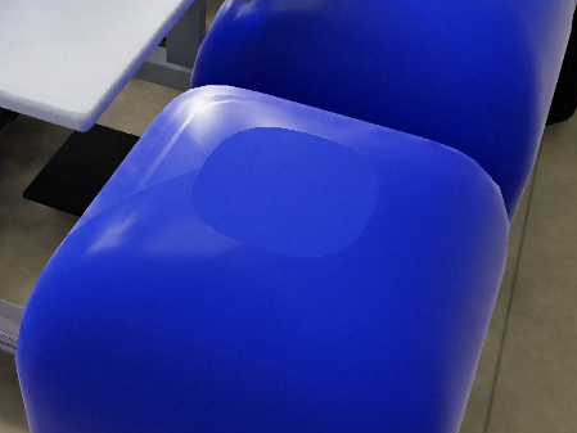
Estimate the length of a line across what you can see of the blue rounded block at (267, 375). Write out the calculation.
Real size ~ 48.1 cm
Edges: (24, 307), (458, 430)
Apparent size = sqrt((458 - 24)**2 + (430 - 307)**2) = 451 px
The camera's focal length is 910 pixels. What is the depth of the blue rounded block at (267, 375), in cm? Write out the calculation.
Depth = focal length * real size / apparent size = 910 * 48.1 / 451 = 97.1 cm
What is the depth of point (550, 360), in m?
1.90
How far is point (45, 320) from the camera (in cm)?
101.1
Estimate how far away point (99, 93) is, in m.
1.25
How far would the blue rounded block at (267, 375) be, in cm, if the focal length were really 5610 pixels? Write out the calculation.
Depth = focal length * real size / apparent size = 5610 * 48.1 / 451 = 598.3 cm
